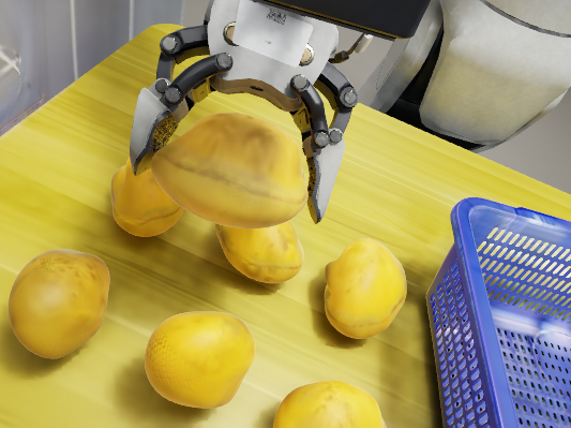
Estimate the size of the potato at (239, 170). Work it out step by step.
Actual size ≈ 8.6 cm
Edge pixels: (152, 170), (303, 170)
Size in the image = 303 - 152 = 151 px
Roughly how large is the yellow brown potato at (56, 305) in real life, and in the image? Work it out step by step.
Actual size ≈ 7.4 cm
Edge pixels: (46, 358), (68, 249)
Size in the image = √((68 - 46)² + (358 - 249)²) = 111 px
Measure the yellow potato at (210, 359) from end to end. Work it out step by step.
Actual size ≈ 6.6 cm
Edge pixels: (144, 359), (253, 359)
Size in the image = 253 - 144 = 109 px
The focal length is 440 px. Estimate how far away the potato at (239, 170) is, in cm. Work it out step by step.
Depth = focal length · actual size / size in the image = 440 · 8.6 / 151 = 25.1 cm
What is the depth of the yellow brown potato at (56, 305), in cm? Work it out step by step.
Depth = focal length · actual size / size in the image = 440 · 7.4 / 111 = 29.3 cm
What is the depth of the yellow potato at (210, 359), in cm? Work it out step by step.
Depth = focal length · actual size / size in the image = 440 · 6.6 / 109 = 26.6 cm
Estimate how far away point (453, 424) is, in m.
0.327
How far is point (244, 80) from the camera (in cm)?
24.8
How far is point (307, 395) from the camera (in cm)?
28.8
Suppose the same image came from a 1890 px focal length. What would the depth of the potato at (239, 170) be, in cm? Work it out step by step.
Depth = focal length · actual size / size in the image = 1890 · 8.6 / 151 = 107.6 cm
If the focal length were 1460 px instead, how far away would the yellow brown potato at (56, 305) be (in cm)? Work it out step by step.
Depth = focal length · actual size / size in the image = 1460 · 7.4 / 111 = 97.3 cm
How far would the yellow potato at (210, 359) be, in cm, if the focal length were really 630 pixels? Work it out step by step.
Depth = focal length · actual size / size in the image = 630 · 6.6 / 109 = 38.1 cm
